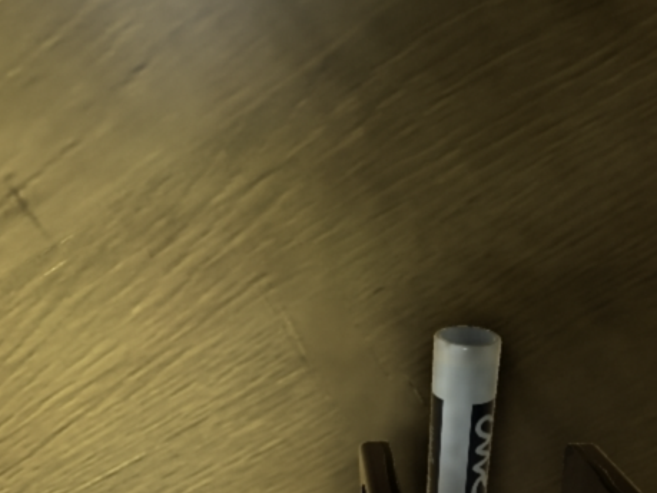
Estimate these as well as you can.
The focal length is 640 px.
Before approaching the spot at column 146, row 2, the arm must first move 0.083 metres to the left and 0.117 metres up.
The end effector points straight at the whiteboard marker at column 464, row 406 after shifting 0.001 metres to the left and 0.014 metres up.
The Euclidean distance from the gripper fingertips to the spot at column 69, row 450 is 0.125 metres.
The whiteboard marker at column 464, row 406 sits 0.174 metres from the camera.
The forward distance from the fingertips along the gripper's axis to the spot at column 146, row 2 is 0.018 metres.
